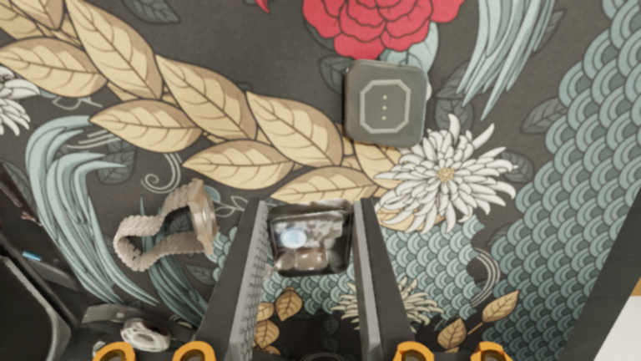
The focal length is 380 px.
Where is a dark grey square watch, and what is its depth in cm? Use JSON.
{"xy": [373, 112], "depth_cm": 18.1}
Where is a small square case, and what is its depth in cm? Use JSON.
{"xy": [310, 249], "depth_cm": 16.0}
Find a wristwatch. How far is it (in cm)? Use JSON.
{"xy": [198, 195], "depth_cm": 19.8}
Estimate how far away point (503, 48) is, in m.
0.168
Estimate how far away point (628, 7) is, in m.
0.157
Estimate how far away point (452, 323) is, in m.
0.282
